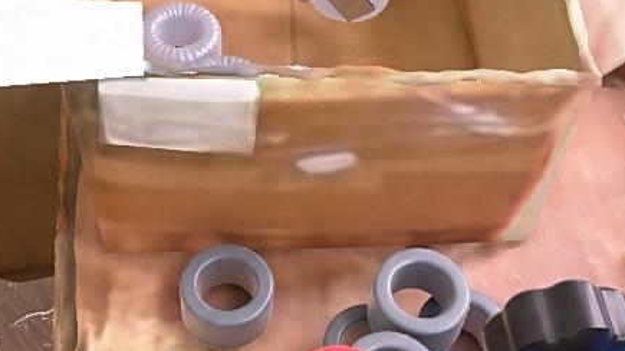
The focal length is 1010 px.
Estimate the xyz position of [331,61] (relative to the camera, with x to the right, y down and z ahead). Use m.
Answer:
(0.015, -0.093, 0.817)

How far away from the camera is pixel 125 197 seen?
0.66m

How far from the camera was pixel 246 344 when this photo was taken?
66.7 centimetres

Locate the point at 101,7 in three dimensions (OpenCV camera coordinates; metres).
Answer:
(-0.123, -0.097, 0.581)

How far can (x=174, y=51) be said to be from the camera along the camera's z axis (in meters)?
0.76

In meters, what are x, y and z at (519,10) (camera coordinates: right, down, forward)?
(0.150, -0.119, 0.723)

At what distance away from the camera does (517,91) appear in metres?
0.60

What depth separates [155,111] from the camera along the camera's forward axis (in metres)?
0.58

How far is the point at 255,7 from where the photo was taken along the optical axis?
33.28 inches

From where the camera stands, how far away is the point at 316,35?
83.2 cm

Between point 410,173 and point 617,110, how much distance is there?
0.25m

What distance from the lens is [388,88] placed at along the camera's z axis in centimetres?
59.0

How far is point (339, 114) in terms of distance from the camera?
60.4cm
